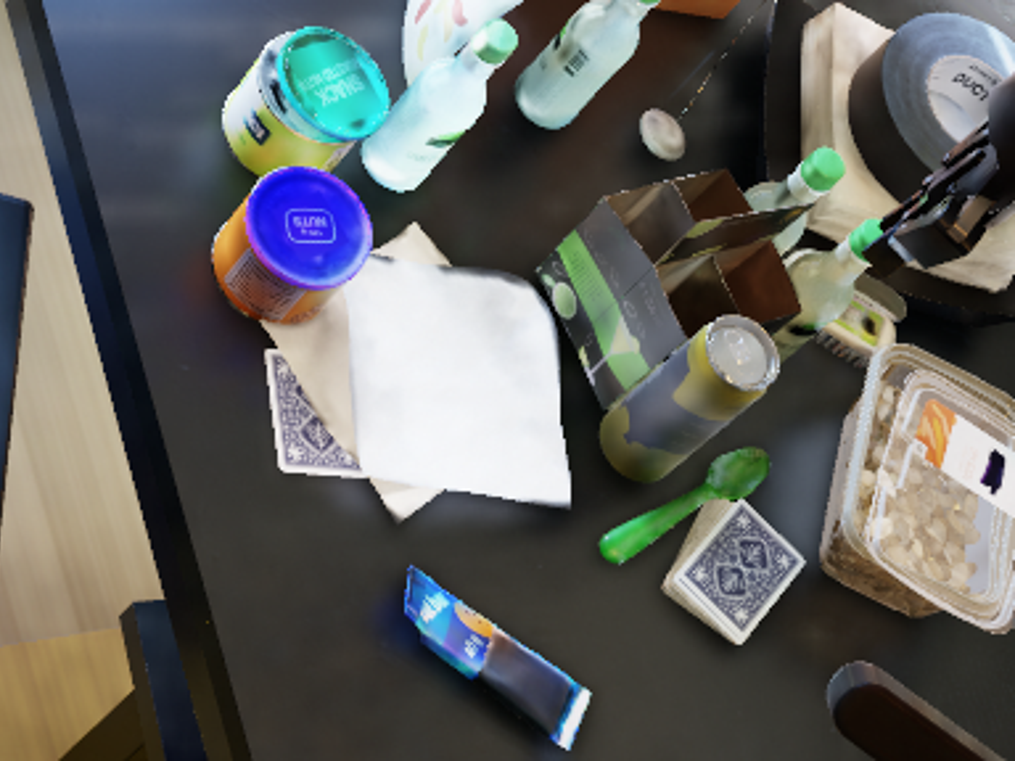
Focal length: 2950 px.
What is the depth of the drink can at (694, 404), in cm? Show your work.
Real size ≈ 5.7 cm
Endpoints: (660, 366), (718, 431)
Apparent size = sqrt((718 - 660)^2 + (431 - 366)^2) = 87 px
Distance = focal length * real size / apparent size = 2950 * 5.7 / 87 = 193.3 cm
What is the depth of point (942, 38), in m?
2.130
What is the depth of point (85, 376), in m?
2.737
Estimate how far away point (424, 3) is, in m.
2.067
